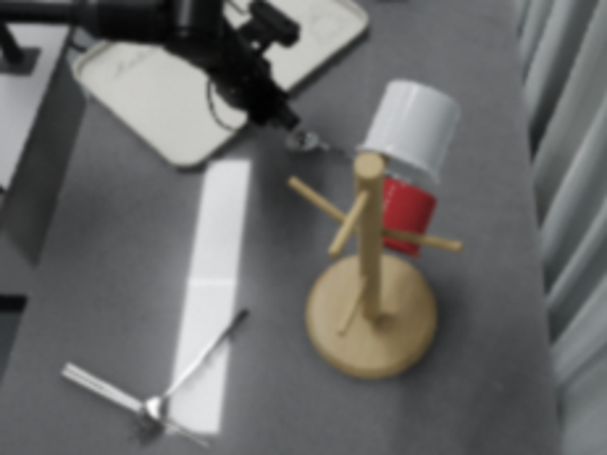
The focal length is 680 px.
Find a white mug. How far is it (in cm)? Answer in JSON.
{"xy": [405, 127], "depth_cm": 53.6}
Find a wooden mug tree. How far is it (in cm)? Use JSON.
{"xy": [377, 303], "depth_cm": 74.3}
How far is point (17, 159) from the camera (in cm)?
100.4
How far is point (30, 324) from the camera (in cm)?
78.2
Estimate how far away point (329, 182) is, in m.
0.889
